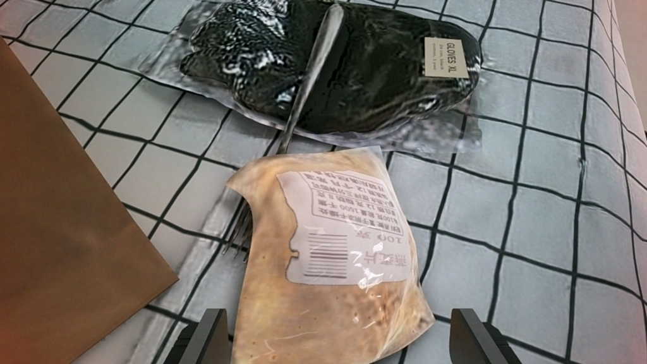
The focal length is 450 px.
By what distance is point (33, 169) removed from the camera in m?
0.150

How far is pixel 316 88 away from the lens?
29.2cm

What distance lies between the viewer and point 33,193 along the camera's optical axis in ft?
0.509

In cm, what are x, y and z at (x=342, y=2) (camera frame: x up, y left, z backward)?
(13.3, -1.4, -33.3)

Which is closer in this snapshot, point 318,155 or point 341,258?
point 341,258

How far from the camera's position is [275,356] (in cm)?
18.9

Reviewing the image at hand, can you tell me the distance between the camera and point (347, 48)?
1.014 feet

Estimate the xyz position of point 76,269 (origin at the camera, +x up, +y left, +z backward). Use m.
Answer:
(-0.037, 0.105, -0.190)

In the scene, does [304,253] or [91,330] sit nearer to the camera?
[304,253]

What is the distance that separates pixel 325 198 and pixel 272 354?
0.072 metres

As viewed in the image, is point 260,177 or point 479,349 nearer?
point 479,349

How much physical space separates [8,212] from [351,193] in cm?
13.7

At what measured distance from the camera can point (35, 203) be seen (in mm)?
158

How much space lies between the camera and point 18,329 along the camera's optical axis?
0.188 m

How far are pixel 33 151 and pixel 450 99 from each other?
235mm

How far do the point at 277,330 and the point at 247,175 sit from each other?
91 millimetres

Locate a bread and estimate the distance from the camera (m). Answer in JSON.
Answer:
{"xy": [307, 220], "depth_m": 0.205}

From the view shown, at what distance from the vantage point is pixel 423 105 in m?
0.289

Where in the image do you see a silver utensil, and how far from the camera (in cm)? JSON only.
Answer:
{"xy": [338, 10], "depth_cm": 30.8}
